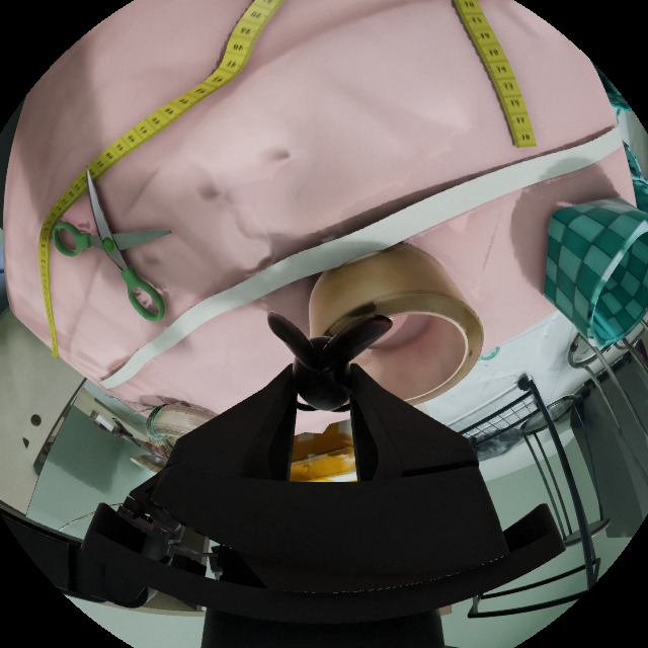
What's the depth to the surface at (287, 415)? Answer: About 106 mm
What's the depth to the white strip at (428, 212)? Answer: About 118 mm
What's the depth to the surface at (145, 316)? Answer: About 168 mm
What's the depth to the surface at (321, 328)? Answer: About 125 mm
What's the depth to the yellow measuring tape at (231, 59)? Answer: About 66 mm
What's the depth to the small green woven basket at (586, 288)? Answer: About 93 mm
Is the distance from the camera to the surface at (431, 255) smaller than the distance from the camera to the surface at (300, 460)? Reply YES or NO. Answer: YES
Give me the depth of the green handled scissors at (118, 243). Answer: About 130 mm
